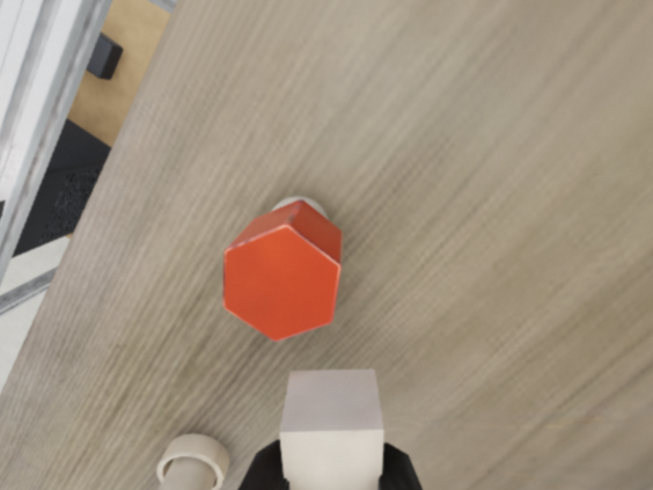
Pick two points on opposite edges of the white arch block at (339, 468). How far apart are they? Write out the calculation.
Actual size: about 2.9 cm
Endpoints: (282, 471), (381, 467)
Size in the image = sqrt((381 - 282)^2 + (471 - 467)^2) = 99 px
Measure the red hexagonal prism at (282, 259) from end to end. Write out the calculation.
Actual size: about 5.1 cm
Endpoints: (280, 340), (284, 206)
Size in the image = sqrt((284 - 280)^2 + (340 - 206)^2) = 134 px
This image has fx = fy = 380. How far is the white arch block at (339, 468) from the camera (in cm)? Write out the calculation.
Distance = focal length * actual size / size in the image = 380 * 2.9 / 99 = 11.1 cm
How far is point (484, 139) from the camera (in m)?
0.18
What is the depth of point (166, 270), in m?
0.20
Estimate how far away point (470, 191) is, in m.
0.19
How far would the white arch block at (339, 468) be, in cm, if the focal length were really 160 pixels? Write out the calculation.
Distance = focal length * actual size / size in the image = 160 * 2.9 / 99 = 4.7 cm
